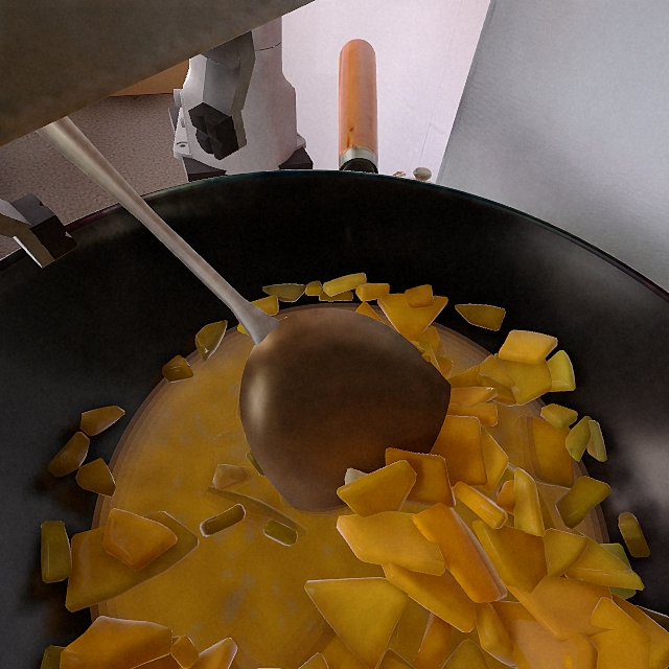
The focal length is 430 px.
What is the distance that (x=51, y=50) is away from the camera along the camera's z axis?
11.3cm

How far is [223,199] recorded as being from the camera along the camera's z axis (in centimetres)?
25.2

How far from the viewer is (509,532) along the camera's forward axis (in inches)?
7.18

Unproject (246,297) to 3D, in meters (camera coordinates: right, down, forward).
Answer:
(-0.055, -0.023, 0.267)

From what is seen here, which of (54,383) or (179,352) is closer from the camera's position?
(54,383)

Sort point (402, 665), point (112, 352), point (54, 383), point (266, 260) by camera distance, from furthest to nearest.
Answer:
point (266, 260) > point (112, 352) > point (54, 383) > point (402, 665)

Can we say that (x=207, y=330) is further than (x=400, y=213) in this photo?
No

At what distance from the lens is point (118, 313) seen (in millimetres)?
227

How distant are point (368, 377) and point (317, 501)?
62 mm

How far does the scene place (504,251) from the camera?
10.31 inches

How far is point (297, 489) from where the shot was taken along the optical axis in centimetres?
19.4

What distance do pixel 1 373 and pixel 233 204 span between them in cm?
14.5

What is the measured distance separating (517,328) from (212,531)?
0.20 m

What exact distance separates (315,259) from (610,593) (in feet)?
0.73

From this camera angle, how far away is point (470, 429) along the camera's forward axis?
212mm

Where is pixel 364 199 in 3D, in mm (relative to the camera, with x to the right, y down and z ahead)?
(19, -86, 272)

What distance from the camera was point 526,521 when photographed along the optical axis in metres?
0.19
